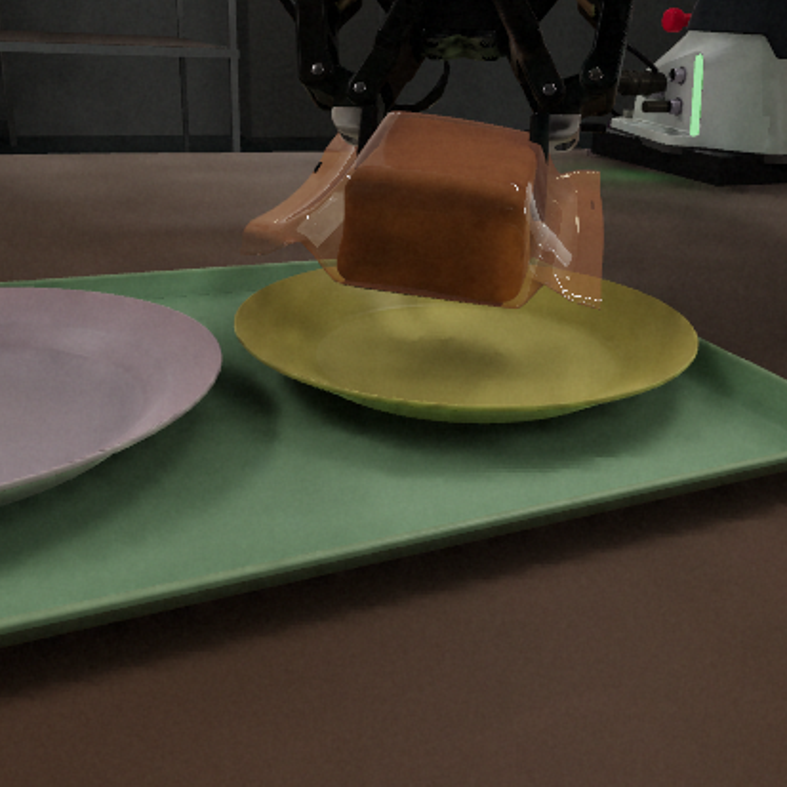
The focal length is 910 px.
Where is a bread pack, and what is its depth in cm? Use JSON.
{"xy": [374, 233], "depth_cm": 32.3}
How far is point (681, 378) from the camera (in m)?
0.372
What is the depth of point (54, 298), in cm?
36.8
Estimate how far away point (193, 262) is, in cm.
51.4
